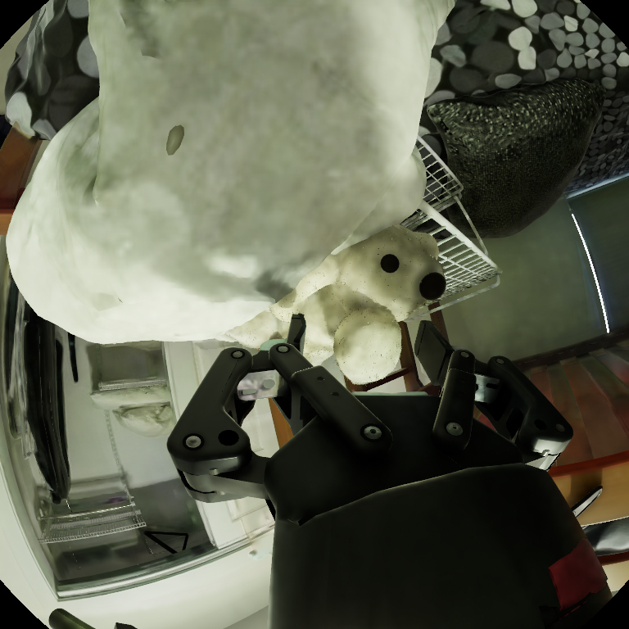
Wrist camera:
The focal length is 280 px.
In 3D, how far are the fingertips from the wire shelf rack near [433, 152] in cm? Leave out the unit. 35.9
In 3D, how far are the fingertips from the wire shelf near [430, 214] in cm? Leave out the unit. 8.8
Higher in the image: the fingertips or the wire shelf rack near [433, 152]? the wire shelf rack near [433, 152]
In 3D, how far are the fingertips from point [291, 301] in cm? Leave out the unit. 4.5
